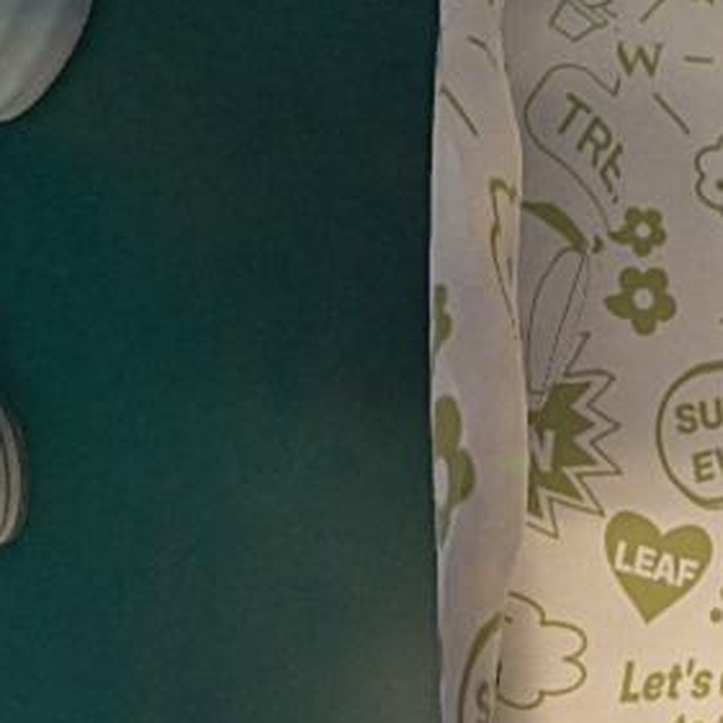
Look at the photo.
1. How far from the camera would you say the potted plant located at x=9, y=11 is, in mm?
209 mm
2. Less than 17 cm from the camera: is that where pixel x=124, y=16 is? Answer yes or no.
No
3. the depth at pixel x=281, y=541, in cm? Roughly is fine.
20 cm
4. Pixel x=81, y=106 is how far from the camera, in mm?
251 mm
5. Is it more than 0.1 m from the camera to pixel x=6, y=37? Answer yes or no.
Yes
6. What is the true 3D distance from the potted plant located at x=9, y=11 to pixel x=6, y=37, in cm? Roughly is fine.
1 cm
